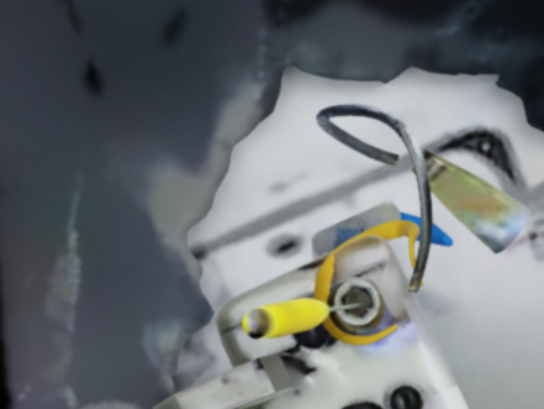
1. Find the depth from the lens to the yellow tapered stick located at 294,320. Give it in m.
1.1 metres.
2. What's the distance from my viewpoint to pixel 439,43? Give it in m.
1.4 metres.
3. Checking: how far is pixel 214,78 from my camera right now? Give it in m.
1.4 metres.
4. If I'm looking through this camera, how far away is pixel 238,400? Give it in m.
1.2 metres.
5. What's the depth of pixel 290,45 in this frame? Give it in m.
1.4 metres.
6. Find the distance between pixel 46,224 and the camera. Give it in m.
1.4 metres.
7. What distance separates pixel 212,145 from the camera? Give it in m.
1.4 metres.
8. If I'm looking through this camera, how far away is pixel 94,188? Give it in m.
1.4 metres.
